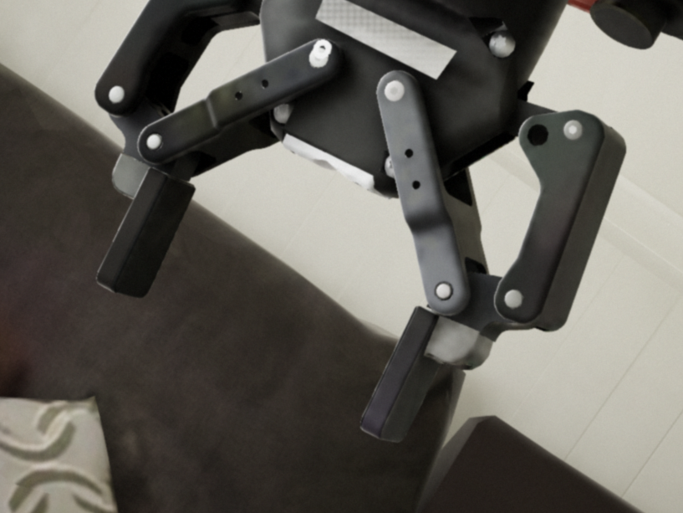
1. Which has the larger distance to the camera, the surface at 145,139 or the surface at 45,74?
The surface at 45,74 is further away.
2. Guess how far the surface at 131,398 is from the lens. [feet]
Close to 7.2 ft.
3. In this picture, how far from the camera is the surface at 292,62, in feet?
Somewhere near 1.9 ft.
